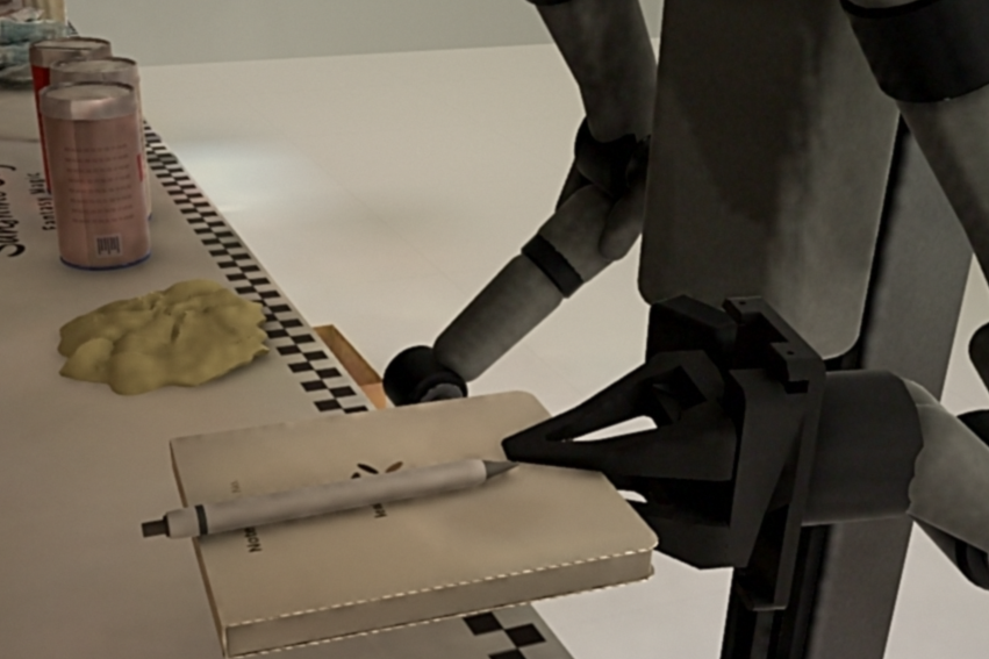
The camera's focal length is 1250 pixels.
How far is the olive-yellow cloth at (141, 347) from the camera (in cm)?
79.6
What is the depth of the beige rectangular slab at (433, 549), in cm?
40.3
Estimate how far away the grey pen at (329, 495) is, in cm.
41.9
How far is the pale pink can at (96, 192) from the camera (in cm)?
86.3
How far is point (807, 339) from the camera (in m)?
0.86
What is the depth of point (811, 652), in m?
1.08
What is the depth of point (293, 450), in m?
0.45
